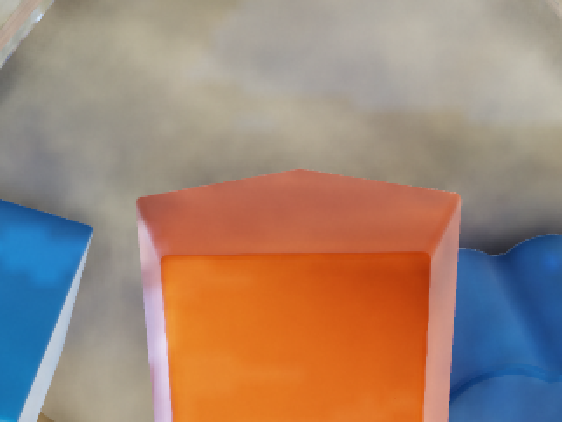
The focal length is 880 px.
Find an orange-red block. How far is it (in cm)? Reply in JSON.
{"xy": [269, 346], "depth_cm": 9.0}
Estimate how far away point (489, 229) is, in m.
0.158
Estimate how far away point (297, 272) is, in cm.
8.6
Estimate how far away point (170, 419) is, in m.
0.096
